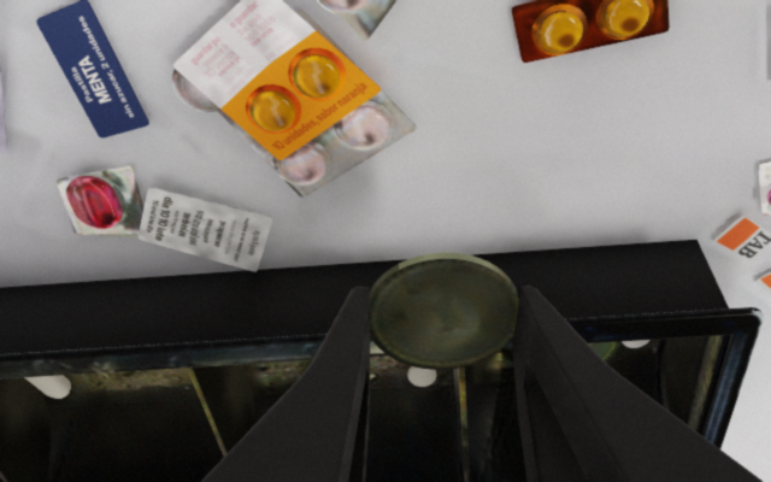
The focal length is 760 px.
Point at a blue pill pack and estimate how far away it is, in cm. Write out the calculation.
Location: (100, 89)
Edges: (60, 8), (124, 132)
Size in the image = √((124 − 60)² + (132 − 8)²) = 140 px
Real size ≈ 3.1 cm
Depth = focal length × real size / size in the image = 760 × 3.1 / 140 = 16.8 cm
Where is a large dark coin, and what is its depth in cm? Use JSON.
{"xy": [410, 316], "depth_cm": 14.8}
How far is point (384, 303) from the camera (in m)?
0.145
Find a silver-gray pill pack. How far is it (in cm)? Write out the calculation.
Location: (204, 228)
Edges: (142, 213), (264, 244)
Size in the image = √((264 − 142)² + (244 − 213)²) = 126 px
Real size ≈ 3.3 cm
Depth = focal length × real size / size in the image = 760 × 3.3 / 126 = 19.9 cm
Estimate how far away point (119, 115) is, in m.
0.180
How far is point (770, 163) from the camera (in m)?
0.188
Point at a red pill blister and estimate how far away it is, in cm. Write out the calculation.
Location: (103, 197)
Edges: (67, 213), (142, 199)
Size in the image = √((142 − 67)² + (213 − 199)²) = 76 px
Real size ≈ 2.1 cm
Depth = focal length × real size / size in the image = 760 × 2.1 / 76 = 21.0 cm
